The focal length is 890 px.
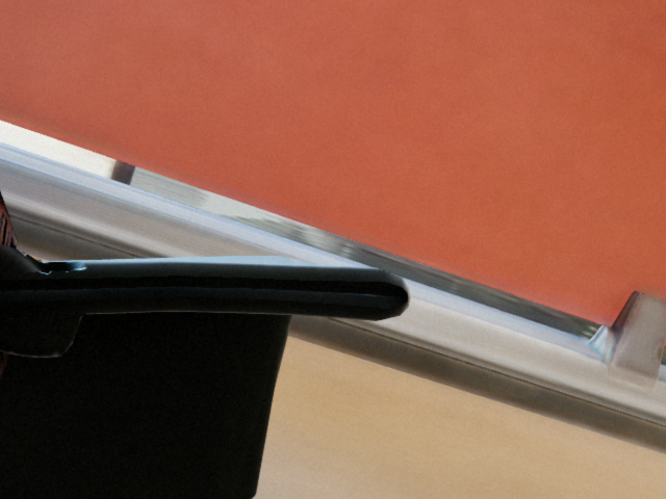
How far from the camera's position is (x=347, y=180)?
2.417ft

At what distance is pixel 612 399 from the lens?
77.2cm

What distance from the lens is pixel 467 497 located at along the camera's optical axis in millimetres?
531

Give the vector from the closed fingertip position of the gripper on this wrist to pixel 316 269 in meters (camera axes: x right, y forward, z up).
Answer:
(0.072, 0.017, 0.003)

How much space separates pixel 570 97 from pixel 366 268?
56.6 cm

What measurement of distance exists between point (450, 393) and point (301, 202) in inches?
7.75

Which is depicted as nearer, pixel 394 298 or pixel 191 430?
pixel 394 298

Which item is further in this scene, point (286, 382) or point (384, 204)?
point (384, 204)

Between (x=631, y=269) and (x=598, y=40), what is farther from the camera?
(x=631, y=269)

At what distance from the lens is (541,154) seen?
75.2cm

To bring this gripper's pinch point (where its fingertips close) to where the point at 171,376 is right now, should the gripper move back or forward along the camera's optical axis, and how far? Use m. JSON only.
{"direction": "forward", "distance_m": 0.085}

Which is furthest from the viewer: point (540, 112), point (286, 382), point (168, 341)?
point (540, 112)

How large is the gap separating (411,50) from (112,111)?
243 millimetres

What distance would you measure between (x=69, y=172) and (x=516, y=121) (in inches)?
14.63

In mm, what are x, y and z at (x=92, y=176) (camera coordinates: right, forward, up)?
(-202, 742, 62)

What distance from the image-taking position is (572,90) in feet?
2.436

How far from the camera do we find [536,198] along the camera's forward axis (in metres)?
0.761

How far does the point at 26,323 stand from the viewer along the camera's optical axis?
174 millimetres

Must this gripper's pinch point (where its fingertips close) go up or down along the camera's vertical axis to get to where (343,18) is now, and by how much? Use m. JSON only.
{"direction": "up", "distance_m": 0.192}

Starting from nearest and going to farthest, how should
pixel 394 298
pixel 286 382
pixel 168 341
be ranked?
pixel 394 298 < pixel 168 341 < pixel 286 382

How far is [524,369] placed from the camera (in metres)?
0.756

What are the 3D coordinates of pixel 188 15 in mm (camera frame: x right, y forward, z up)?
(-112, 690, 182)

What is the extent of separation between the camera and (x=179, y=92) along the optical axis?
0.703 m

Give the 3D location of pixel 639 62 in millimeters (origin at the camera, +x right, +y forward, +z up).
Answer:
(254, 744, 155)

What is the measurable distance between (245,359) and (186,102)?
44.8 centimetres

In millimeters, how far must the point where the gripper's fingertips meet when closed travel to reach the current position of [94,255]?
498

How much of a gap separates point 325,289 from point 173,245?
496 mm
